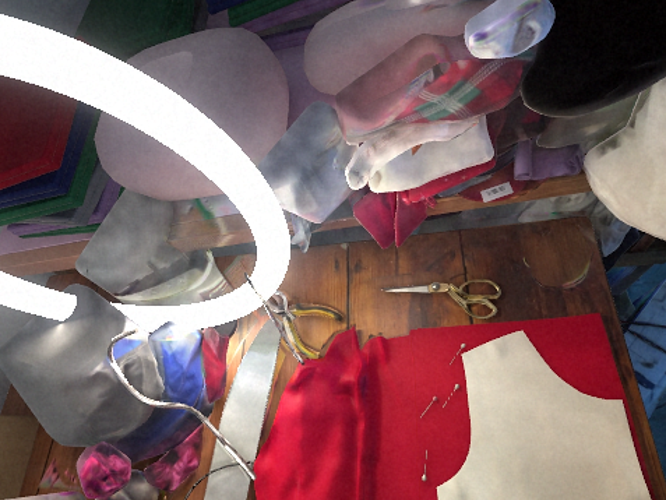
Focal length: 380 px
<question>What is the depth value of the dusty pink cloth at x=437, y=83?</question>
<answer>35.7 cm</answer>
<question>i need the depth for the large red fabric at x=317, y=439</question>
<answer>56.1 cm</answer>
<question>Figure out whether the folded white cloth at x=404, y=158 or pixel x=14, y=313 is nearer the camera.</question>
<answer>The folded white cloth at x=404, y=158</answer>
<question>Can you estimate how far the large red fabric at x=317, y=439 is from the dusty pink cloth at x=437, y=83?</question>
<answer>50.1 cm</answer>
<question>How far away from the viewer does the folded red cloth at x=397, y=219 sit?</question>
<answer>55.8 cm</answer>
